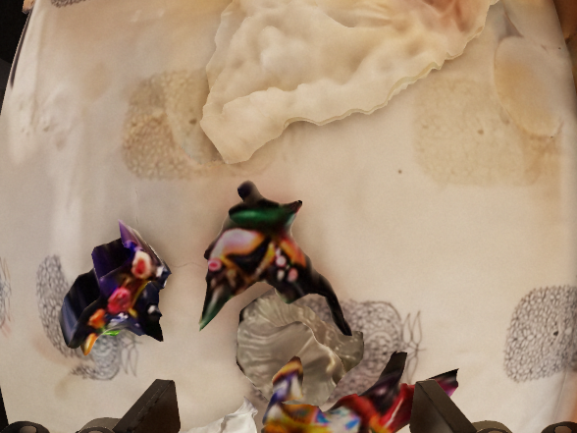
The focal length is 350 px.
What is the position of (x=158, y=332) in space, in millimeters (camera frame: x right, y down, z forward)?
(-96, 85, 238)

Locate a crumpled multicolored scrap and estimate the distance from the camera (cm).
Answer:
[252,250], 19.7 cm

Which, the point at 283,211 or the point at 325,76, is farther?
the point at 325,76

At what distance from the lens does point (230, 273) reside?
0.695ft

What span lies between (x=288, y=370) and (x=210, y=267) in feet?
0.25

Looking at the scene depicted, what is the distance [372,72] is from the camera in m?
0.21

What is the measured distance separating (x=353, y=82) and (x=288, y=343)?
0.17m

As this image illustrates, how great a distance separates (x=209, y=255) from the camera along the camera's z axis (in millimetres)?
207

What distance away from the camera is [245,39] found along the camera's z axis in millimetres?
219

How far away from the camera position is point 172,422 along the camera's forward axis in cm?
10.1

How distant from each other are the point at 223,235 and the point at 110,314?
0.308 feet

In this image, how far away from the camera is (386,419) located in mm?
208

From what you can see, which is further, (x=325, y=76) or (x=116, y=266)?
(x=325, y=76)

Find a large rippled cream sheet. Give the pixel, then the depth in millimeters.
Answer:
[308,23], 207 millimeters

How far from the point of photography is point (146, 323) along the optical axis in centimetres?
23.3

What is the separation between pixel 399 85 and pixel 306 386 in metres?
0.20

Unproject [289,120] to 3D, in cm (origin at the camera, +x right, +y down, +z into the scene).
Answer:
(0.1, -6.3, 22.3)

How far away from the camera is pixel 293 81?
0.762 ft
